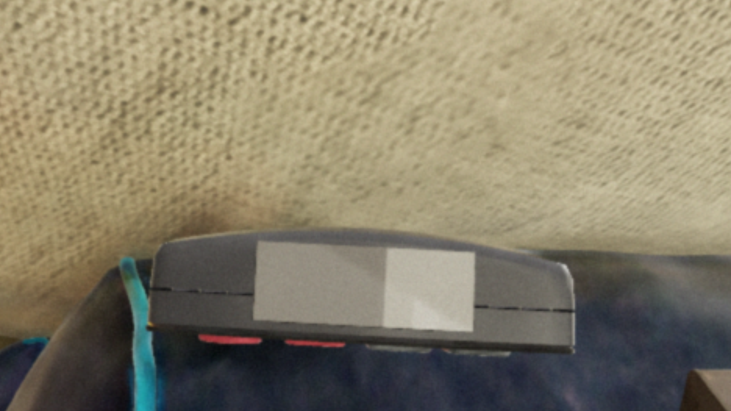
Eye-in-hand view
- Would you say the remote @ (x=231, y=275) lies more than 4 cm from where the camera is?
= yes
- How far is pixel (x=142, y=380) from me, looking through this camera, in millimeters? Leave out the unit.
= 173
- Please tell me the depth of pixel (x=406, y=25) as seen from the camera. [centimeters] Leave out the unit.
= 15.5
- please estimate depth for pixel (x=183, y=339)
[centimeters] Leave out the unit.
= 18.8
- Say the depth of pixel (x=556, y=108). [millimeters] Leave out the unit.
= 182
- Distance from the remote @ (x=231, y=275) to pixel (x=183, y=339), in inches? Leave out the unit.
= 4.2
